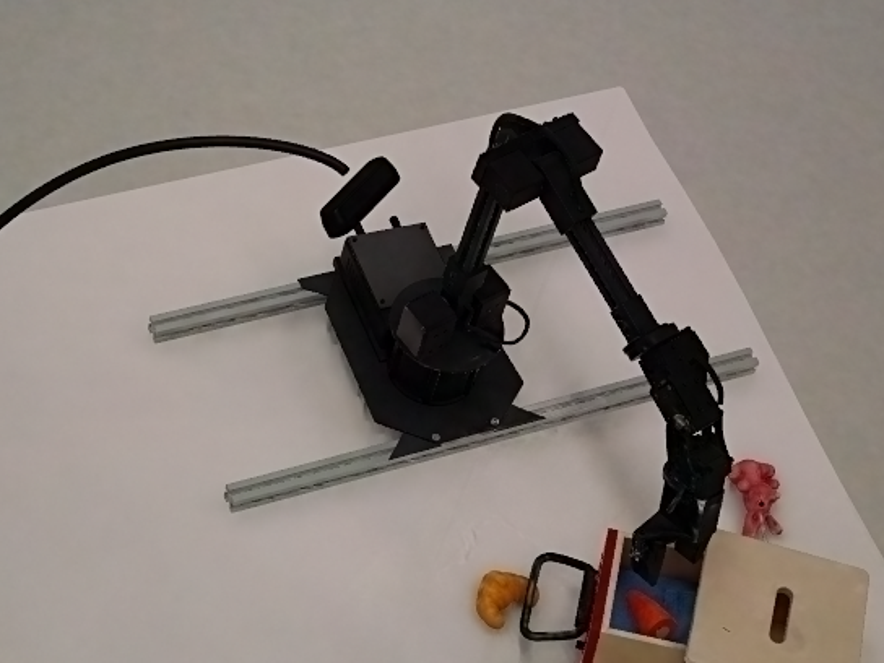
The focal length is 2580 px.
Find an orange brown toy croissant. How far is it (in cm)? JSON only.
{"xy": [502, 590], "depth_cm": 239.7}
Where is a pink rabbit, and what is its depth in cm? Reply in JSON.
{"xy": [746, 485], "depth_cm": 252.1}
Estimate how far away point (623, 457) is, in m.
2.56
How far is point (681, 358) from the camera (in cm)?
221.7
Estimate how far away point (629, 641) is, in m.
2.31
